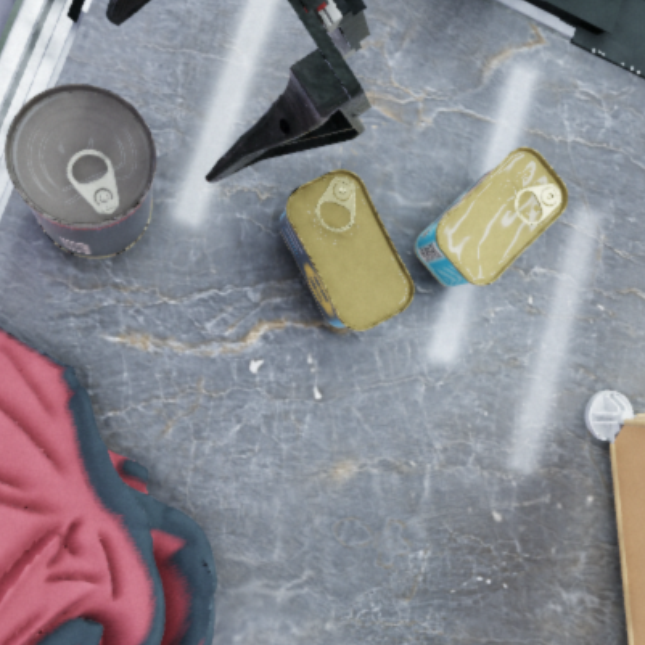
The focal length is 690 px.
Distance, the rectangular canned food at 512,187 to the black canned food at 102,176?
Approx. 27.0 cm
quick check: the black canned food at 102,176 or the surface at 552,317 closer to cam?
The black canned food at 102,176
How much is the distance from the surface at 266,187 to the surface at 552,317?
Approx. 23.5 cm
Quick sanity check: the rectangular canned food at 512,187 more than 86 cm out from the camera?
No
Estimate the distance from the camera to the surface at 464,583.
Approx. 49.6 cm
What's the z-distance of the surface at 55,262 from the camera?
Approx. 43.7 cm
